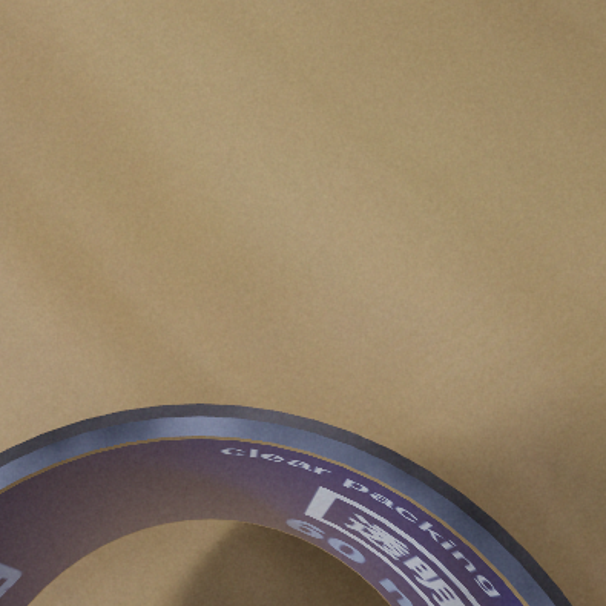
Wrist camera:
**Question:** i need the depth for point (x=148, y=499)
Answer in cm. Reply in plain English.
**Answer:** About 10.1 cm from the camera.

**Question:** From where the camera stands, is point (x=292, y=447) or point (x=408, y=594) closer? Reply in plain English.
**Answer:** Point (x=292, y=447) sits closer.

**Question:** Depth reading at point (x=105, y=493) in cm? Reply in plain English.
**Answer:** 9.0 cm, roughly.

**Question:** How far back from the lens is point (x=513, y=545) in cm? Reply in plain English.
**Answer:** The depth is 7.4 cm.

